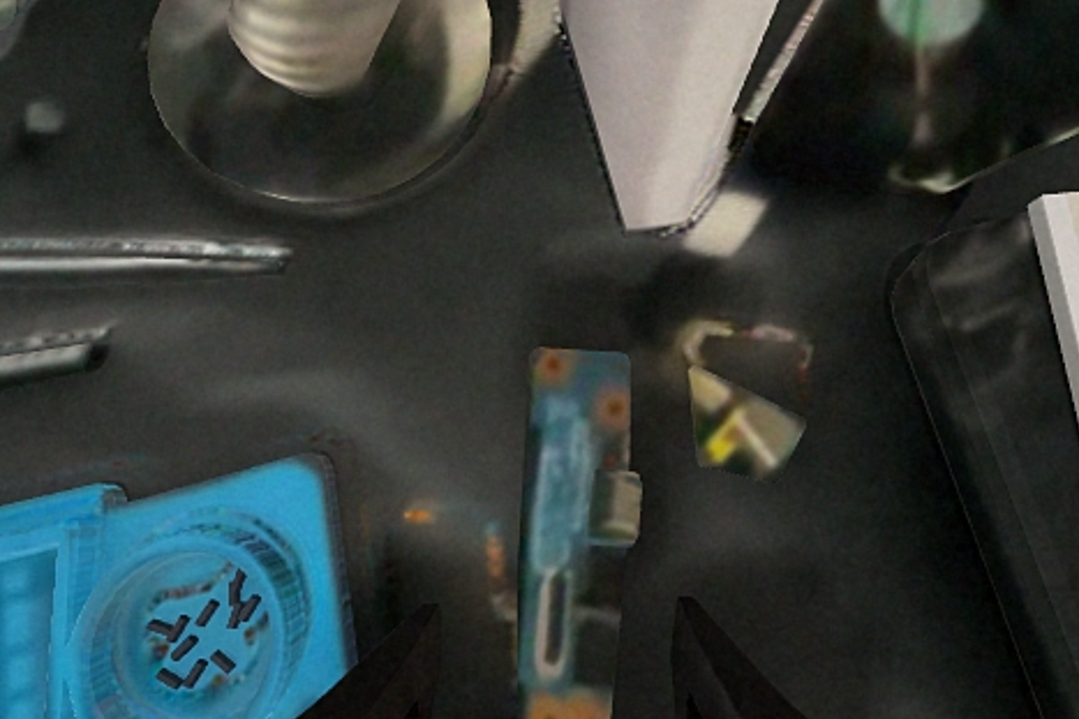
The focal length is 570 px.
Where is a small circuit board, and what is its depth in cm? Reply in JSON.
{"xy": [569, 475], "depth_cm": 11.6}
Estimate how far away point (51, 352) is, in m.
0.120
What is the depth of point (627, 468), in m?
0.116
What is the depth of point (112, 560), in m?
0.113
